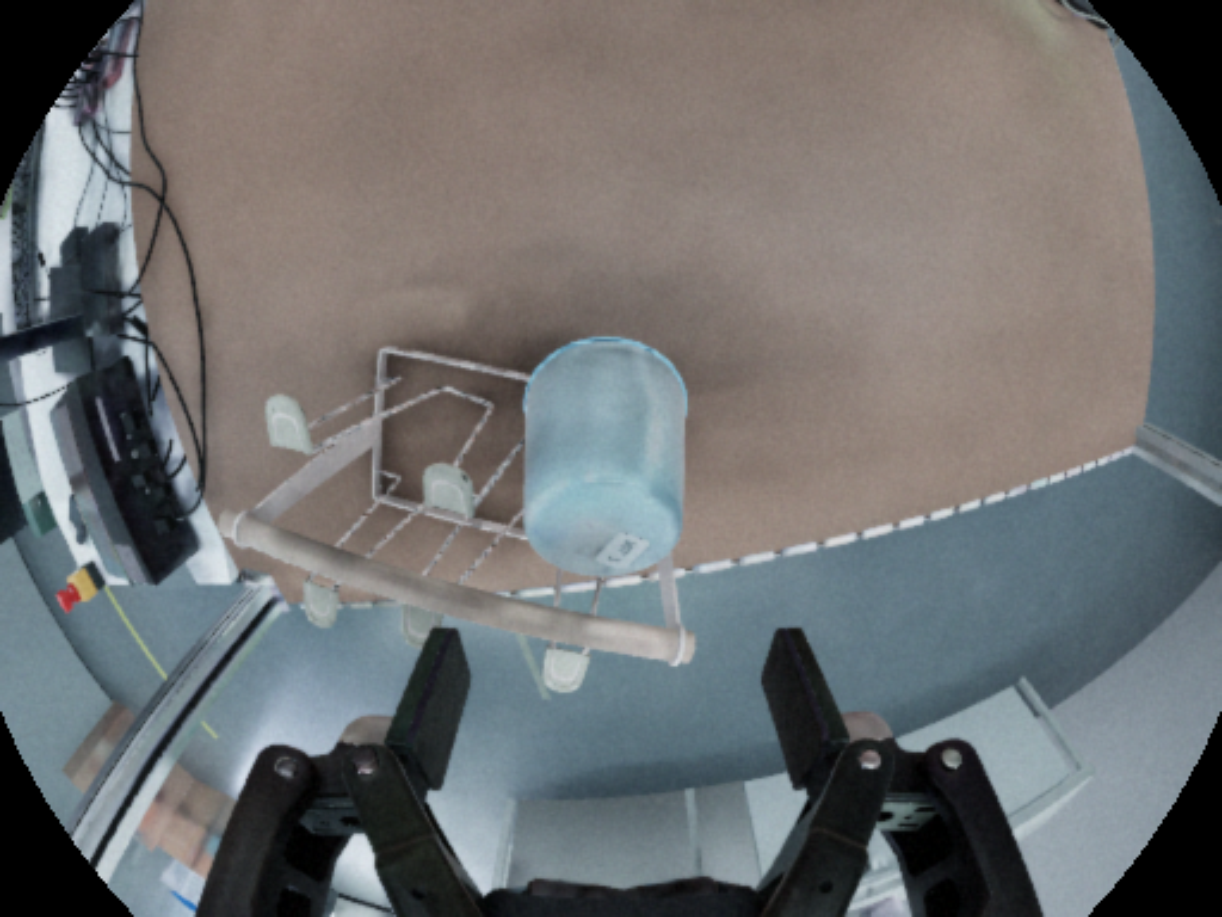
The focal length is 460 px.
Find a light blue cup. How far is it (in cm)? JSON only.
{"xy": [636, 483], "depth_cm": 17.1}
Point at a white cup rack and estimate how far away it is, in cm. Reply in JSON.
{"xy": [492, 610], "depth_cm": 18.0}
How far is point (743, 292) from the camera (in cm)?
29.5
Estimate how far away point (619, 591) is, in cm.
127.1
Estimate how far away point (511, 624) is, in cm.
18.1
